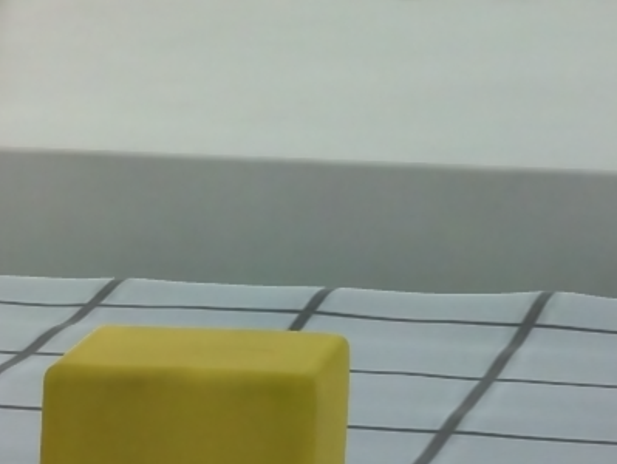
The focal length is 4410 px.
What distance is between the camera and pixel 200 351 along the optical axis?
55.1 centimetres

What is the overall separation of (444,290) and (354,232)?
21 millimetres

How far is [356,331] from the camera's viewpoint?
2.518 feet

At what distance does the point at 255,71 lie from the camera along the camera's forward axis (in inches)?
40.33

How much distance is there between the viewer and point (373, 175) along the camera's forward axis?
87.8cm

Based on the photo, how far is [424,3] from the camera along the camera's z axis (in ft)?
3.901

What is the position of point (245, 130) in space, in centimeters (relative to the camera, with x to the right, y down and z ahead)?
(-1.3, -2.1, 92.0)

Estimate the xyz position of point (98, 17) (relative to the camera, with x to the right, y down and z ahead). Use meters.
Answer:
(-0.054, -0.055, 1.135)

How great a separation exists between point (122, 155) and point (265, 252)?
0.035 meters

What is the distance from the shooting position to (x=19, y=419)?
68.3 cm

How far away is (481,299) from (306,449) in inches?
10.19

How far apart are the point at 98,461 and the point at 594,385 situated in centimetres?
19.6

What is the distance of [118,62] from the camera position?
103.7 centimetres

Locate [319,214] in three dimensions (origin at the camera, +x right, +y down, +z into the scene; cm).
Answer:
(0.2, -0.4, 88.0)

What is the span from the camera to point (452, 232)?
87.8 centimetres

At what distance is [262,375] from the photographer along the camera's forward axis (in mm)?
538

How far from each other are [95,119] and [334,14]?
23.3cm

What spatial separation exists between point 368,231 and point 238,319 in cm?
10.9
